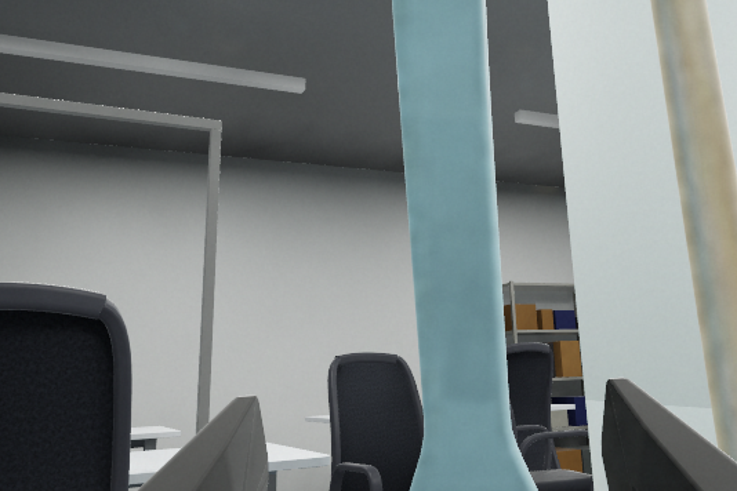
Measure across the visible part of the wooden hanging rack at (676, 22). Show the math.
Real size ≈ 1.5 cm
Opposite edges: (675, 165), (734, 155)
Apparent size = √((734 - 675)² + (165 - 155)²) = 60 px
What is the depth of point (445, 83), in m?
0.163
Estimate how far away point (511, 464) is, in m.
0.141
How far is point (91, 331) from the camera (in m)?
1.314
